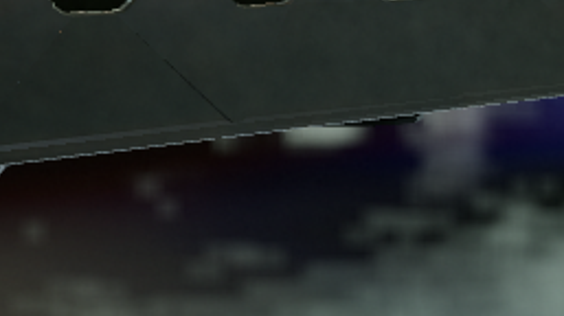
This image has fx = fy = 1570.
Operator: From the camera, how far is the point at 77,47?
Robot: 166 mm
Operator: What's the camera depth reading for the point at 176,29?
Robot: 175 mm
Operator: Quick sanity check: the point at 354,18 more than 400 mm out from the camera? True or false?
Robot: false
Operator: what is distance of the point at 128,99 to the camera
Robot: 172 mm
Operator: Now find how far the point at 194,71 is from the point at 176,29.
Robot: 6 mm
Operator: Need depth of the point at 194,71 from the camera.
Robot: 177 mm
